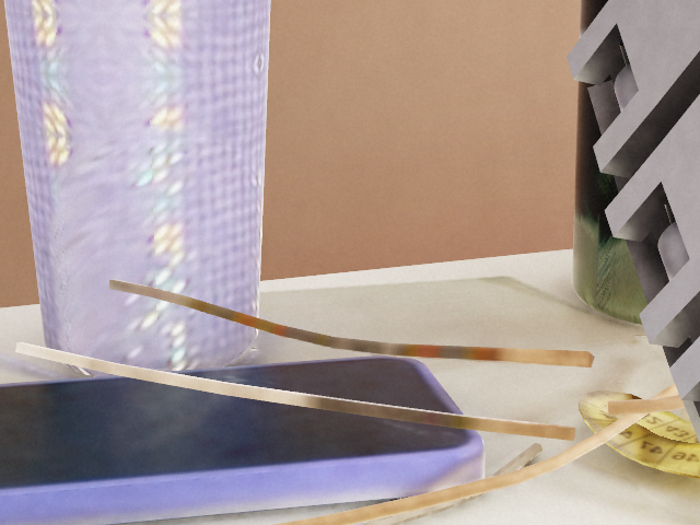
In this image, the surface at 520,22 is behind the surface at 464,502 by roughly 95 cm.
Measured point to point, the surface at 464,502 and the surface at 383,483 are 2 cm apart.
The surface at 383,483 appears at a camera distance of 41 cm.
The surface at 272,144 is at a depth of 131 cm.
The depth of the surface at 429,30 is 133 cm.
